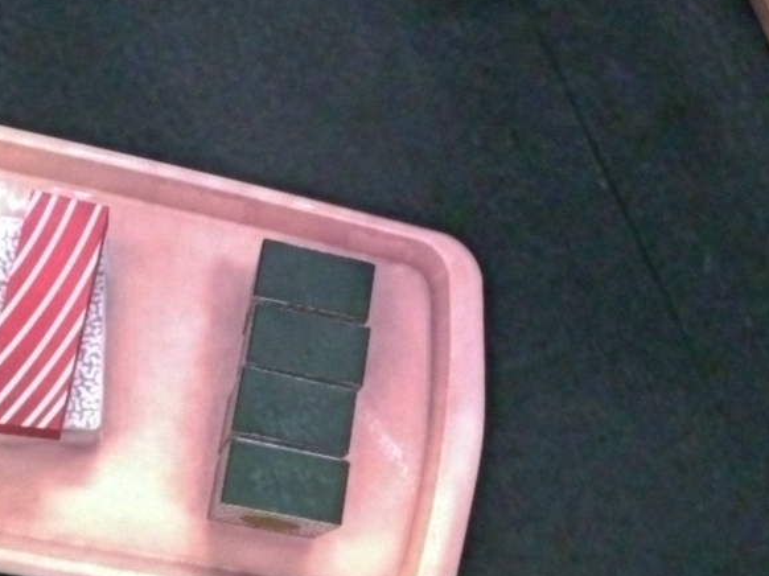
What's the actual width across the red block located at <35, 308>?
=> 2.5 centimetres
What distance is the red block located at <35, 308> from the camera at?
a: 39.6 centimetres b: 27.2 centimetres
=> b: 27.2 centimetres
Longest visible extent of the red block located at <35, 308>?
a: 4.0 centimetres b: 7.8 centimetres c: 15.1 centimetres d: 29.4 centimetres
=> b: 7.8 centimetres
